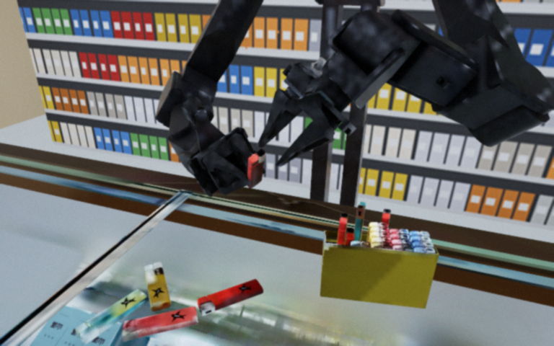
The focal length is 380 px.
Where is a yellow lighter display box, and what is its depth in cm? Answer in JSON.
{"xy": [410, 288], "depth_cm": 45.4}
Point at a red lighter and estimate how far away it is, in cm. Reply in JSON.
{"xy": [258, 158], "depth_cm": 46.0}
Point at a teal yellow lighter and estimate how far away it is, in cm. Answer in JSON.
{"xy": [89, 332], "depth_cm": 41.1}
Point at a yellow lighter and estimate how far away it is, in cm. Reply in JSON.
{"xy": [156, 275], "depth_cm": 49.4}
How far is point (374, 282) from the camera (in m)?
0.458
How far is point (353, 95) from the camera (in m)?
0.425
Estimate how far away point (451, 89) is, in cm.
52.9
